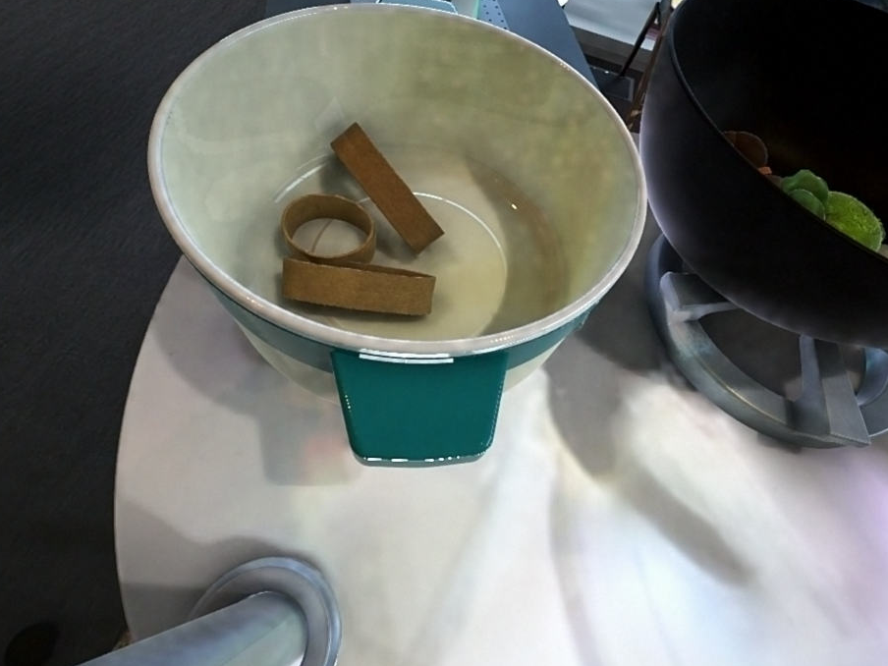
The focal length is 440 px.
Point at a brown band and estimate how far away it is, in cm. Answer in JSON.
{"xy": [365, 171], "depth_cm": 15.1}
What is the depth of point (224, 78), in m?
0.121
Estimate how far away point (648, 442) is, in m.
0.175
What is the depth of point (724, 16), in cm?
19.4
